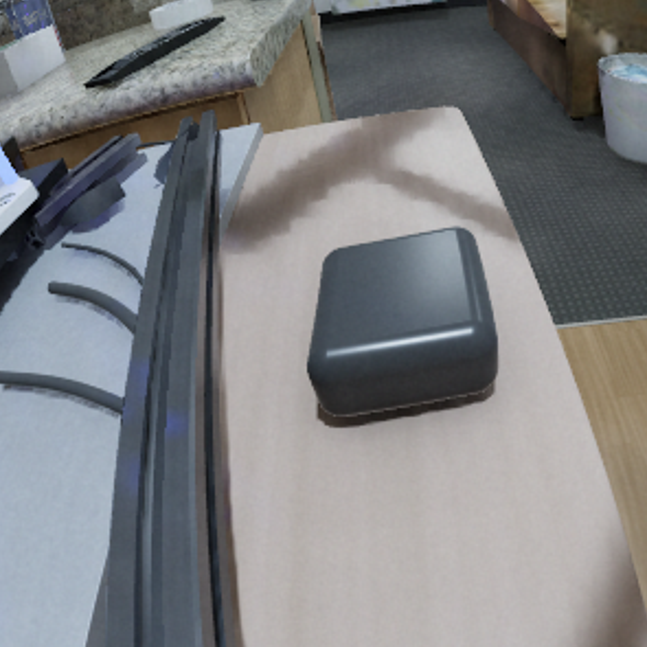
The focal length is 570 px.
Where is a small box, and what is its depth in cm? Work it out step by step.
Pixel: (406, 323)
Endpoints: (311, 338), (490, 305)
Span in the image = √((490 − 311)² + (338 − 305)²) = 182 px
Real span ≈ 5.8 cm
Distance from the camera = focal length × real span ÷ span in the image = 570 × 5.8 ÷ 182 = 18.2 cm
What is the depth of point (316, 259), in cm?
26.6
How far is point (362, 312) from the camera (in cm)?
18.2
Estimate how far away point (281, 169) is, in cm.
35.1
